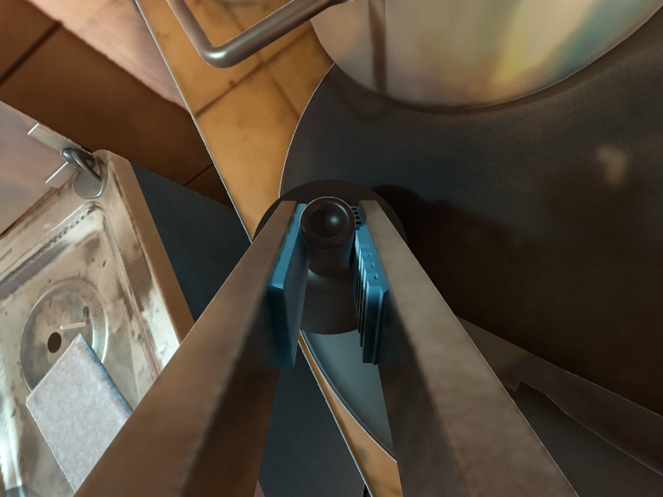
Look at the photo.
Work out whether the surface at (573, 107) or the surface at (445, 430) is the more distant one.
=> surface at (573, 107)
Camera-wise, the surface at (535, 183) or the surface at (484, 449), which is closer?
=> surface at (484, 449)
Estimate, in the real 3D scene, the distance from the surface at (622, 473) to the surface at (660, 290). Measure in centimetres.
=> 7.9
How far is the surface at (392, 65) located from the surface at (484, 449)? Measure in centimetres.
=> 13.4
